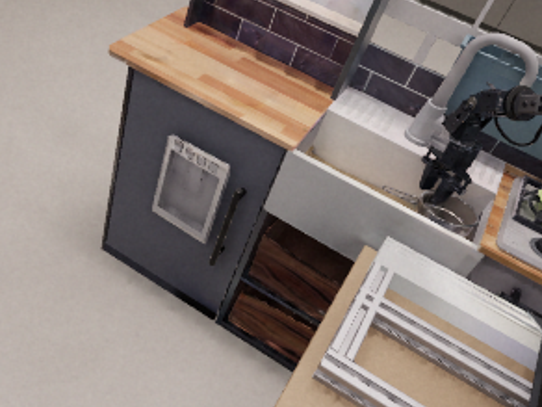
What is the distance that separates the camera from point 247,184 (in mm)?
1082

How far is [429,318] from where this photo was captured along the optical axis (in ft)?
2.65

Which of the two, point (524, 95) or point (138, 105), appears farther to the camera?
point (138, 105)

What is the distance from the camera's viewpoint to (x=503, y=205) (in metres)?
1.04

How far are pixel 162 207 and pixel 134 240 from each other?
0.17 metres

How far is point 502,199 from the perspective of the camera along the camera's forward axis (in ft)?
3.45

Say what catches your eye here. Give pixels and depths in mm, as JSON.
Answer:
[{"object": "tap spout", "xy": [515, 45], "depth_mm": 967}, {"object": "dark blue-grey door", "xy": [192, 218], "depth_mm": 1185}]

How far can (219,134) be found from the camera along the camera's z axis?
3.443 feet

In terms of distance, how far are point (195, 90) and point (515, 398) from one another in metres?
0.67

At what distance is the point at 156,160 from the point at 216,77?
0.21 metres

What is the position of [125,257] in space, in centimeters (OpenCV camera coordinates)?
(-35.2, 12.8, 135.0)

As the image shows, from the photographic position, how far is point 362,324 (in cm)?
72.2

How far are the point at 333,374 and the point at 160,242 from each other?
69.4 centimetres

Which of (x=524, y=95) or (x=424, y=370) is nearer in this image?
(x=424, y=370)

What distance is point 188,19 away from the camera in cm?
116.9

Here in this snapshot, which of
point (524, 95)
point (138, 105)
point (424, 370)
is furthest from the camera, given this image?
point (138, 105)

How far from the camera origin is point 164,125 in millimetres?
1092

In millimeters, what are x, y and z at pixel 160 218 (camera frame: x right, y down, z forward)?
(-242, 32, 1227)
